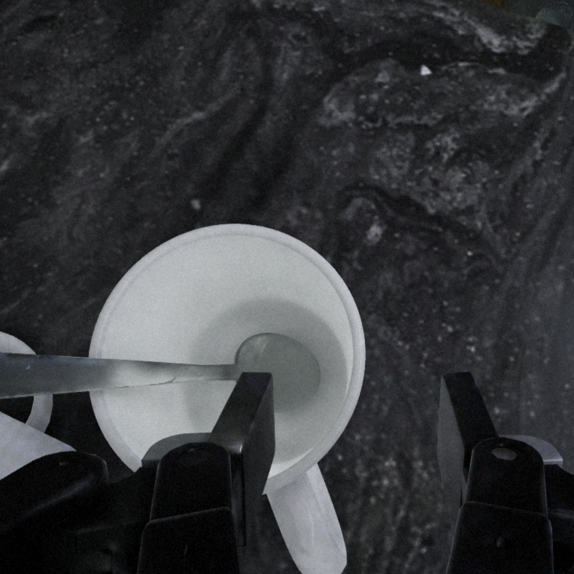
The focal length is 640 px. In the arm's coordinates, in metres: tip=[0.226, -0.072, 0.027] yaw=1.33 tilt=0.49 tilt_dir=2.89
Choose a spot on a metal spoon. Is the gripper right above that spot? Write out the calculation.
Metal spoon: pixel (29, 380)
Spot straight below the gripper: (356, 425)
Offset right in the image: about -0.081 m
Offset up in the image: about 0.008 m
Image right, in the arm's axes = (cos(yaw), sin(yaw)) = (cos(1.33), sin(1.33)) = (0.238, 0.971)
Image up, in the arm's axes = (-sin(yaw), cos(yaw)) = (-0.971, 0.238)
Move = offset right * image right + offset up * image up = -0.081 * (0.238, 0.971) + 0.008 * (-0.971, 0.238) = (-0.027, -0.077) m
Goal = tip + move = (0.226, -0.072) + (-0.027, -0.077) = (0.199, -0.149) m
Distance to move = sqrt((-0.027)^2 + (-0.077)^2) = 0.082 m
Lined up (within 0.02 m)? 0.082 >= 0.02, so no
